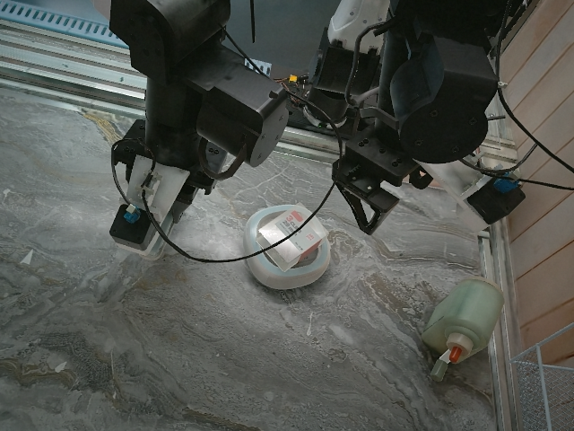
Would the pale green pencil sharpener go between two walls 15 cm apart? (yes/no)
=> Yes
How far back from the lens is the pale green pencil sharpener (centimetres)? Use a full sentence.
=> The pale green pencil sharpener appears at a camera distance of 55.9 cm.
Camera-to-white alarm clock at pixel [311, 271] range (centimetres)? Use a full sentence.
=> From where the picture was taken, the white alarm clock at pixel [311, 271] is about 61.0 cm away.
